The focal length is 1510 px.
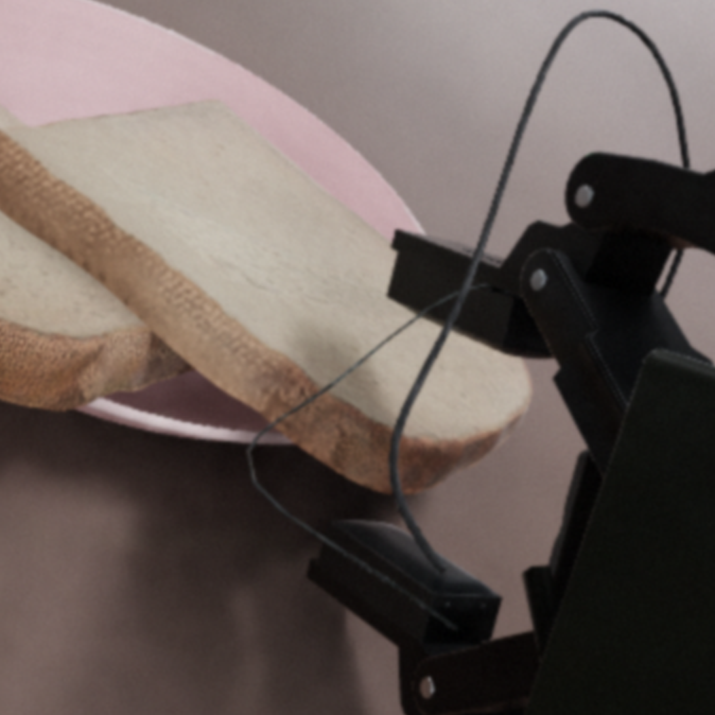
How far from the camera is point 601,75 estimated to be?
775 mm

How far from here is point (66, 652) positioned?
0.325 meters

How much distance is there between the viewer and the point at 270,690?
343mm

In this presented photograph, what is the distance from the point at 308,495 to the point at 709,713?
0.226 meters

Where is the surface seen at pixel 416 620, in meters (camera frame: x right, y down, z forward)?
(0.013, 0.056, 0.323)

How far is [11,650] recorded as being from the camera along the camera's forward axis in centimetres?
31.9

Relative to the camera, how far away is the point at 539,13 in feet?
2.637

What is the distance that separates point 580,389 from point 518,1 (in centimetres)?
56.1

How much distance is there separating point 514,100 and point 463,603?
1.335ft

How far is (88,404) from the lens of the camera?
0.346 meters

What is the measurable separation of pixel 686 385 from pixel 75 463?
207 mm

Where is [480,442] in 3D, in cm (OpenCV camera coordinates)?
(3.1, 2.1, 37.7)

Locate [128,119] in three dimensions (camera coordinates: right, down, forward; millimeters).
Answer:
(-62, -65, 415)

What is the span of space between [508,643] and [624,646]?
0.301ft

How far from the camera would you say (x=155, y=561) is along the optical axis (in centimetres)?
35.8

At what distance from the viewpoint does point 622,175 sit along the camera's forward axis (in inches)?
11.04

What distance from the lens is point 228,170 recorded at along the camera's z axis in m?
0.422
